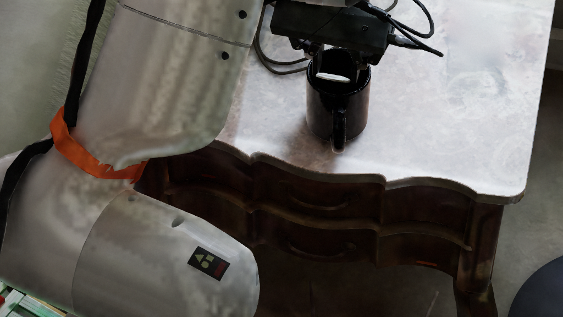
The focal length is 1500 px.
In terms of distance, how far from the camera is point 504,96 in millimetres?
2013

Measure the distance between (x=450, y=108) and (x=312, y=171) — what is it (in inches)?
8.34

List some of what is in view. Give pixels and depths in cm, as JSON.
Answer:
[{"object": "electrical cord", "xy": [254, 41], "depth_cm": 206.4}]

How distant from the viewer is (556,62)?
9.051ft

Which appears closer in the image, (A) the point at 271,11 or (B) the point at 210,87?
(B) the point at 210,87

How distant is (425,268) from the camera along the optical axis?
8.225ft

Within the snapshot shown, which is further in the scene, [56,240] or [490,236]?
[490,236]

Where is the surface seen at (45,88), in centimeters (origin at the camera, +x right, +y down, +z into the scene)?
(-29.1, -8.6, 185.4)

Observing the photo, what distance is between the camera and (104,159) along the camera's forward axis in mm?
1154

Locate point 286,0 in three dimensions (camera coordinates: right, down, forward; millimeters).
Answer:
(5, -181, 1725)

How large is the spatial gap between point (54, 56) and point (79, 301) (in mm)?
766

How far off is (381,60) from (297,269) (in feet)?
1.854

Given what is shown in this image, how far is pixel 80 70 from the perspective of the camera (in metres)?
1.171

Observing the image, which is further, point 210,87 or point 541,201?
point 541,201

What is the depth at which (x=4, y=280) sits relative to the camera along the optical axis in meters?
1.197

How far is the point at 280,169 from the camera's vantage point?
199.6cm

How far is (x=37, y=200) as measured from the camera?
1.161 meters

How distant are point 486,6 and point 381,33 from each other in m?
0.456
